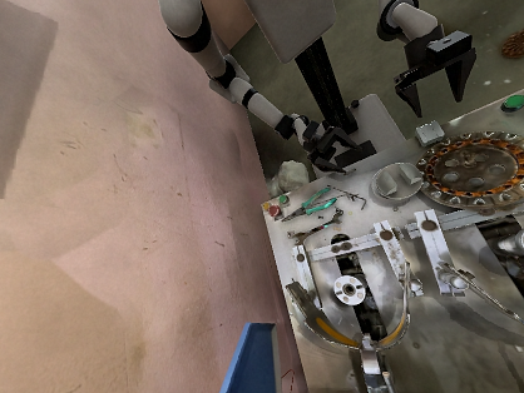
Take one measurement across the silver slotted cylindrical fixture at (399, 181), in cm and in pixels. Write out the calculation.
True size ~ 7.6 cm
Edges: (399, 163), (399, 198)
Apparent size = 198 - 163 = 35 px
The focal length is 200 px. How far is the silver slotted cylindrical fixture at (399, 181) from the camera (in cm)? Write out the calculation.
Distance from the camera = focal length * true size / apparent size = 200 * 7.6 / 35 = 43.4 cm
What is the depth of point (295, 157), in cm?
157.9
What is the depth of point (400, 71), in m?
1.245
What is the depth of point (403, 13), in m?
0.348
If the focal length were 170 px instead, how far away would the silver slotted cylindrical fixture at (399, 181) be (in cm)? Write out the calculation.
Distance from the camera = focal length * true size / apparent size = 170 * 7.6 / 35 = 36.9 cm
